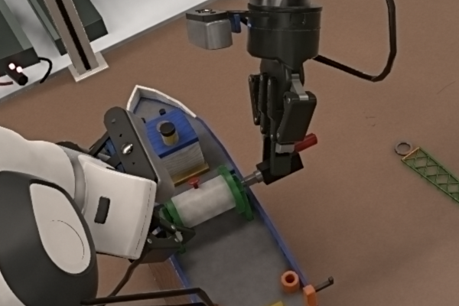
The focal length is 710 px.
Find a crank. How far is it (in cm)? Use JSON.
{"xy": [264, 168], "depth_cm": 77.2}
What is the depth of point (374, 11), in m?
1.241
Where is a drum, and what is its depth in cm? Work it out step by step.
Position in the image: (213, 203)
Edges: (170, 215), (237, 186)
Apparent span = sqrt((237 - 170)**2 + (215 - 186)**2) = 73 px
Actual span ~ 7.6 cm
Distance = focal length * actual span / apparent span = 710 * 7.6 / 73 = 73.9 cm
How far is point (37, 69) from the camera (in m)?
1.308
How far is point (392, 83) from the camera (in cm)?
114.0
